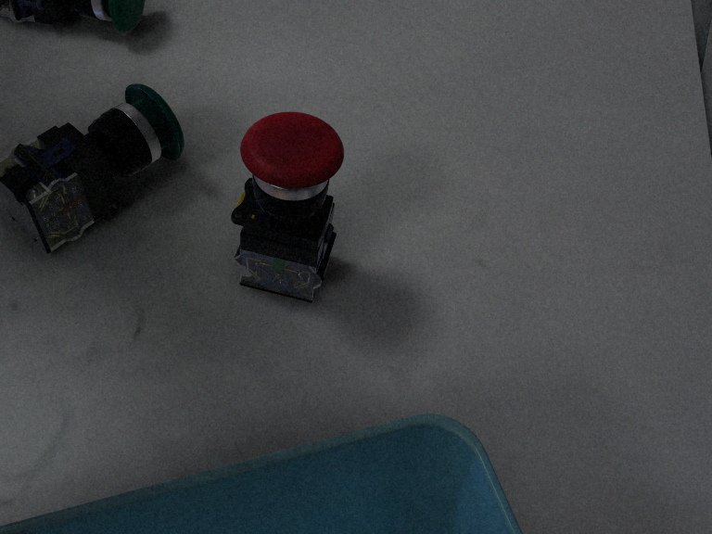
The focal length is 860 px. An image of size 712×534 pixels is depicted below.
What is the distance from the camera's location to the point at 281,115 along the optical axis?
32.4cm

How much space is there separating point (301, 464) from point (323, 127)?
0.15m

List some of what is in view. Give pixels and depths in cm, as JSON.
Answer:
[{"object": "red button", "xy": [294, 195], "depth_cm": 31.8}, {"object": "green button", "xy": [41, 179], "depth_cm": 34.8}]

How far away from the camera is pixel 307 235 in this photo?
0.34 m

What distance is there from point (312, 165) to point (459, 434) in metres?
0.13

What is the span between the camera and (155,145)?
376 mm

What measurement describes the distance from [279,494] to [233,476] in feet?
0.06

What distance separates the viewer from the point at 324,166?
0.31 meters

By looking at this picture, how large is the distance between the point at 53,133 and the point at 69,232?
0.137 feet

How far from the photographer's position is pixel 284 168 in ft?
1.01

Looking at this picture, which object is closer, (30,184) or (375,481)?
(375,481)

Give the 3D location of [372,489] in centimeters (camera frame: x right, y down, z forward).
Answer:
(0.4, 6.1, 23.7)

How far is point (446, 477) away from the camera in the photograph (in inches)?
9.17

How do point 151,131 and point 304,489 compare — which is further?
point 151,131

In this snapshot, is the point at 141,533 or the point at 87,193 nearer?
the point at 141,533

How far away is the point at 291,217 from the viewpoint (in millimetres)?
328

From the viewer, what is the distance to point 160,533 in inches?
8.46

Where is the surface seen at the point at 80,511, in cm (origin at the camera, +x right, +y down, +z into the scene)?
(-6.3, 5.6, 19.6)
